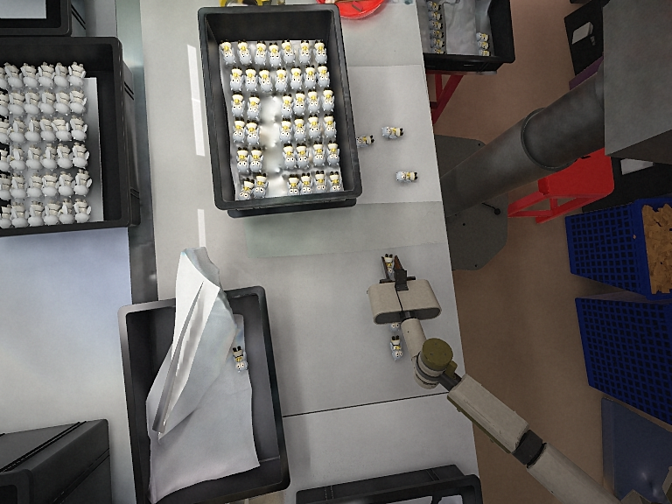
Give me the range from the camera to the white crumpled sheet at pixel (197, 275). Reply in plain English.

Along the camera's viewing axis, the white crumpled sheet at pixel (197, 275) is 21.0 in out.

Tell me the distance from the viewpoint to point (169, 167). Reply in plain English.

By my estimate, point (169, 167) is 31.0 in from the camera.

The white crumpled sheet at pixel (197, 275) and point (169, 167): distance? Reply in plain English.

Taking depth into account, the white crumpled sheet at pixel (197, 275) and point (169, 167) are 16.2 in apart.

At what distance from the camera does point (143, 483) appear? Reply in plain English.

The camera sees point (143, 483) at a depth of 25.2 in.

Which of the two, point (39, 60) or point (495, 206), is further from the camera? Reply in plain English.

Of the two, point (39, 60) and point (495, 206), the farther is point (495, 206).

